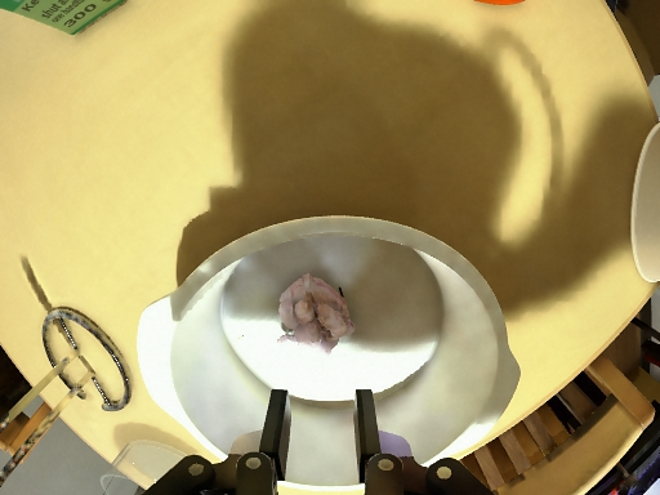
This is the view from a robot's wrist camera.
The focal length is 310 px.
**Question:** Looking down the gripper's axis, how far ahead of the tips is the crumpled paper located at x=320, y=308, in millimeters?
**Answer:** around 75 millimeters

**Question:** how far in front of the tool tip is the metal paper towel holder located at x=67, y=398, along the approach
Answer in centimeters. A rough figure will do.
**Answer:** around 5 centimeters

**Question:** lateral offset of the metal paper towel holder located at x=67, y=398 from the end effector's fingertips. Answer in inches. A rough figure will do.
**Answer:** 10 inches left

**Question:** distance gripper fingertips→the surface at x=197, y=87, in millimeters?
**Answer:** around 218 millimeters

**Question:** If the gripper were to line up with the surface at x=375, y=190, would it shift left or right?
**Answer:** right

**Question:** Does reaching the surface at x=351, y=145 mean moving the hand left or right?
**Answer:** right

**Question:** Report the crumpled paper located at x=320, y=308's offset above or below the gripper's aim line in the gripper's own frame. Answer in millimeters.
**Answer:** 12 millimeters up

